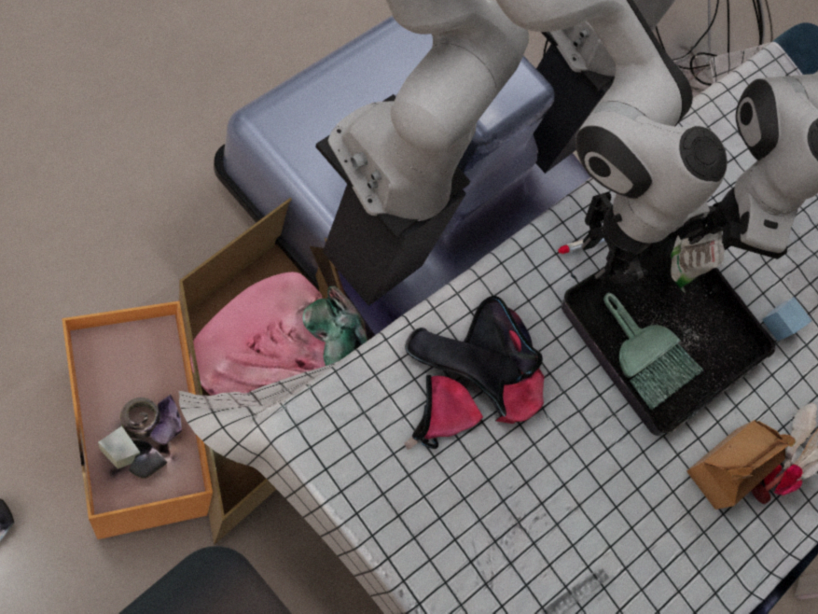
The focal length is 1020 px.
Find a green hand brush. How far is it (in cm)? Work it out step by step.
Position in the image: (644, 353)
Endpoints: (605, 295), (677, 390)
Span in the image = √((677 − 605)² + (390 − 295)²) = 119 px
Physical span ≈ 19.5 cm
Depth = focal length × physical span ÷ span in the image = 1020 × 19.5 ÷ 119 = 167.1 cm
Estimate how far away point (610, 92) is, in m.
1.27
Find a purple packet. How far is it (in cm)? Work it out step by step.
Position in the image: (167, 425)
Endpoints: (163, 444), (173, 400)
Span in the image = √((173 − 163)² + (444 − 400)²) = 45 px
Physical span ≈ 8.2 cm
Depth = focal length × physical span ÷ span in the image = 1020 × 8.2 ÷ 45 = 185.9 cm
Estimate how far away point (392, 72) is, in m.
2.17
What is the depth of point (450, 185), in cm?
165.7
